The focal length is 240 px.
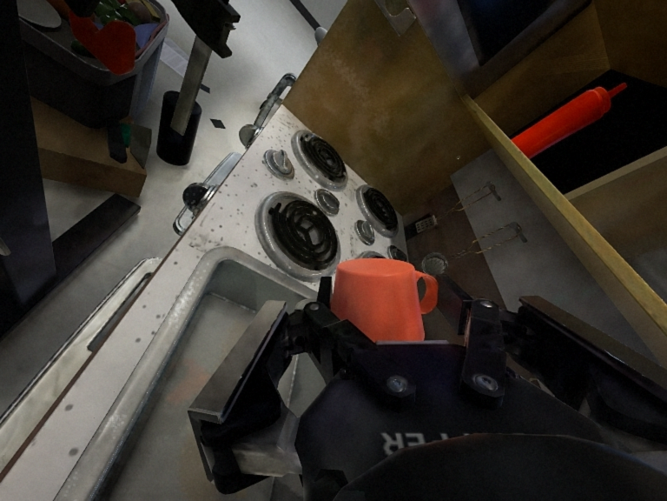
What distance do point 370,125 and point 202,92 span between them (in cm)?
112.4

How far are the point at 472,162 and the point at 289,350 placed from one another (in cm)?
55.0

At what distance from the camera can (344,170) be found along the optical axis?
0.468 meters

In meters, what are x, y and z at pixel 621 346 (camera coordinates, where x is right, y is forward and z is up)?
(0.097, 0.079, -0.032)

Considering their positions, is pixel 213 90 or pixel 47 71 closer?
pixel 47 71

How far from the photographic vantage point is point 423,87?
0.416 metres

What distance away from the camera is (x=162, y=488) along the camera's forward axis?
0.183 metres

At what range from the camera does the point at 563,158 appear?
14.07 inches

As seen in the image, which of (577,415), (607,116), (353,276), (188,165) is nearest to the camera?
(577,415)

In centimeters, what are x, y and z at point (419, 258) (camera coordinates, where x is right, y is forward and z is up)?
(18.5, 50.7, -1.8)

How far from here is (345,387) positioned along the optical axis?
73 millimetres

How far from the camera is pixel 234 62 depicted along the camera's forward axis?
1485mm

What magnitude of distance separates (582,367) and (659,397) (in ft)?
0.057

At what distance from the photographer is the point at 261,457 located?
6.4cm

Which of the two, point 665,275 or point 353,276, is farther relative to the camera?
point 665,275

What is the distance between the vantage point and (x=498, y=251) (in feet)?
1.180

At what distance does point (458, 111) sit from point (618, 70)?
0.217 meters

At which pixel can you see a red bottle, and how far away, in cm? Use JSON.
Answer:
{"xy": [595, 99], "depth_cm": 26.2}

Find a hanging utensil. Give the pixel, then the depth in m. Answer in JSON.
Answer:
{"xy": [437, 263], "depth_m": 0.397}
